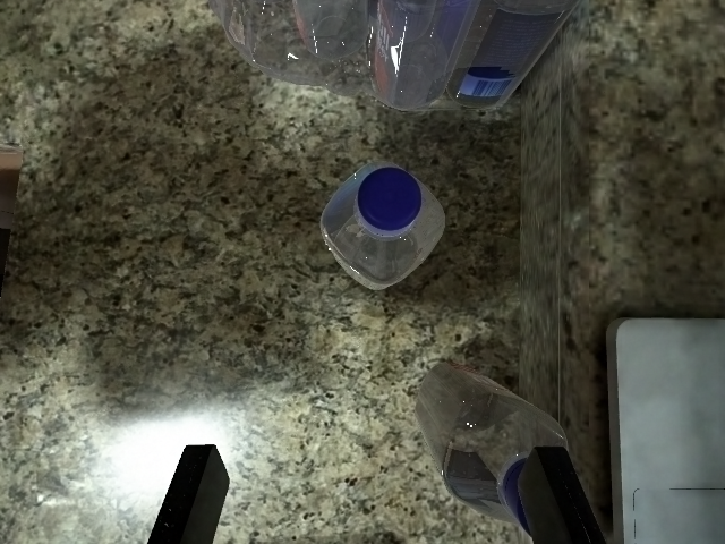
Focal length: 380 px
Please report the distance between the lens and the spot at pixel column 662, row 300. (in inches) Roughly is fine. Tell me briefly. Roughly 9 inches from the viewpoint.
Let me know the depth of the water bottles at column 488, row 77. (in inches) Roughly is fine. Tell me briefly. Maybe 12 inches.
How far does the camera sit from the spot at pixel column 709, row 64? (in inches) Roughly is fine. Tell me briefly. Approximately 9 inches.
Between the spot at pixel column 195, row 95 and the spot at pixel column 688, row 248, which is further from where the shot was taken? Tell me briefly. The spot at pixel column 195, row 95 is deeper.
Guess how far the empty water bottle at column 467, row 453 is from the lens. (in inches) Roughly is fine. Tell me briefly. 8 inches or so.
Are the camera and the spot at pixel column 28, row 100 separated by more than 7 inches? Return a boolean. True
